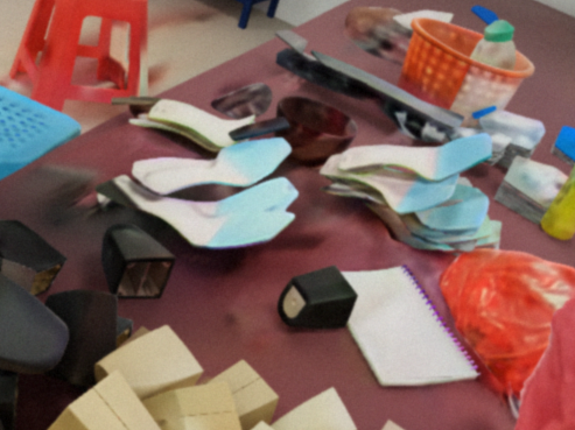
farther from viewpoint pixel (x=495, y=85) vs the spiral notebook at (x=408, y=349)	pixel (x=495, y=85)
pixel (x=505, y=159) observed depth	1488 millimetres
pixel (x=329, y=77) compared to pixel (x=245, y=240), nearer	pixel (x=245, y=240)
pixel (x=211, y=394) depth	570 millimetres
viewer distance to pixel (x=547, y=418)	673 millimetres
viewer distance to pixel (x=378, y=91)	1442 millimetres
pixel (x=547, y=418) ↔ the spiral notebook at (x=408, y=349) distance	198 millimetres
Euclidean pixel (x=378, y=91)–pixel (x=211, y=394)	988 millimetres
